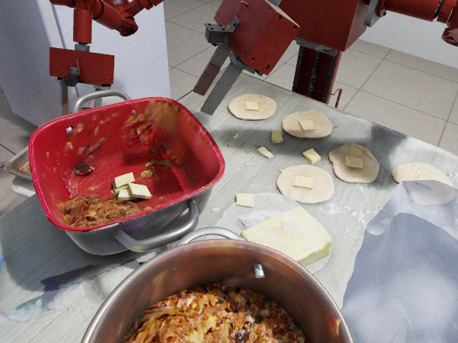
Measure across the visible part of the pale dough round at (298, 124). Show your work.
Physical size: about 11.1 cm
Opposite edges: (280, 124), (331, 124)
Size in the image = 331 - 280 = 51 px
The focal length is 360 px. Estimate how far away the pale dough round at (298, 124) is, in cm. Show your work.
Distance from the camera = focal length * physical size / size in the image = 360 * 11.1 / 51 = 78.4 cm
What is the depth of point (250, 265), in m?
0.40
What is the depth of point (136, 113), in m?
0.63
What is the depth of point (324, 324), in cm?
35.5
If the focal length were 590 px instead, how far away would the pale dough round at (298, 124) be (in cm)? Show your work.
Distance from the camera = focal length * physical size / size in the image = 590 * 11.1 / 51 = 128.4 cm
